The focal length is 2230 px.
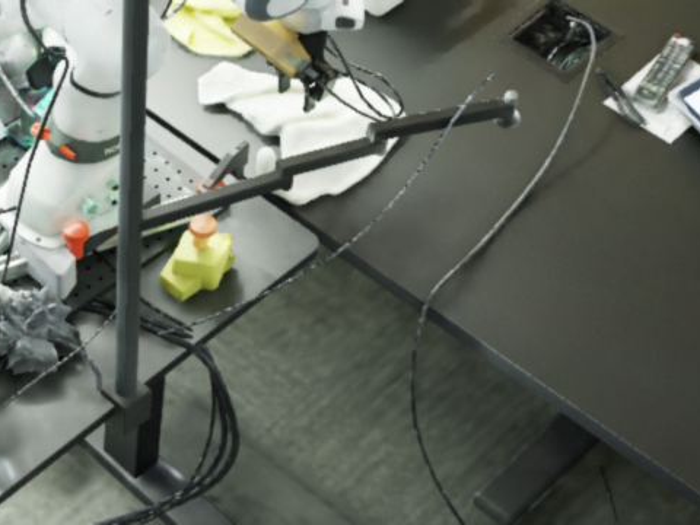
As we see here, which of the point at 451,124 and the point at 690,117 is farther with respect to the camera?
the point at 690,117

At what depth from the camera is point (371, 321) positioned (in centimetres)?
422.5

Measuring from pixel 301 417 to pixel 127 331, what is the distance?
1129 millimetres

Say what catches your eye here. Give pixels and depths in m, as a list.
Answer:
- remote control (664,80): 3.638 m

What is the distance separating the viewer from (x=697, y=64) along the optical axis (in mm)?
3697

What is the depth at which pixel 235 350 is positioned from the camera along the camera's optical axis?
415.1cm

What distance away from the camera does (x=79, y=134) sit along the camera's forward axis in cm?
311.4

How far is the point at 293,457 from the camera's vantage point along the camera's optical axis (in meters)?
4.001

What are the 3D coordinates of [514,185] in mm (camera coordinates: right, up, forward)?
(256, 120, 3479)

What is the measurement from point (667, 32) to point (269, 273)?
90.7 centimetres

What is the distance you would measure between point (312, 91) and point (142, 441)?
2.502 ft

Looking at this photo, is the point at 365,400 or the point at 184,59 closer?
the point at 184,59

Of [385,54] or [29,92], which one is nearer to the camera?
[29,92]

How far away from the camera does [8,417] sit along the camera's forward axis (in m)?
3.042

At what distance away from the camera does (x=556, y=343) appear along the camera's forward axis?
3.273 meters

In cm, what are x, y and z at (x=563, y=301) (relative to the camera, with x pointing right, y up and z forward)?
(31.9, -5.8, 332.9)

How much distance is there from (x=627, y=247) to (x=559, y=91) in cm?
34.6

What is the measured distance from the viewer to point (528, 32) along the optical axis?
3.723m
